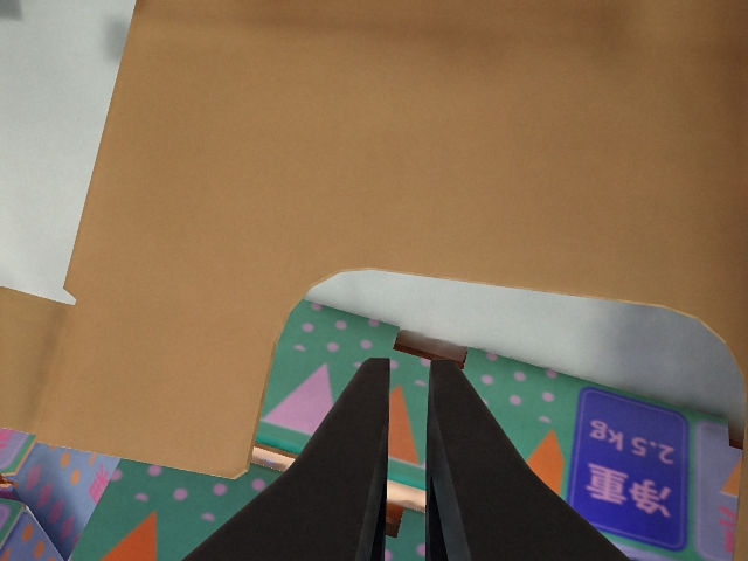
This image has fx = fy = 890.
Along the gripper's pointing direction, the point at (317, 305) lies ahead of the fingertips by 0.288 meters.
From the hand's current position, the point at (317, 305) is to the left.
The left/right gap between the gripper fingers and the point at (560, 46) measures 0.039 meters right.
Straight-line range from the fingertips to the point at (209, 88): 0.164 meters.
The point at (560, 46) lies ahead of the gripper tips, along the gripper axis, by 0.146 meters.
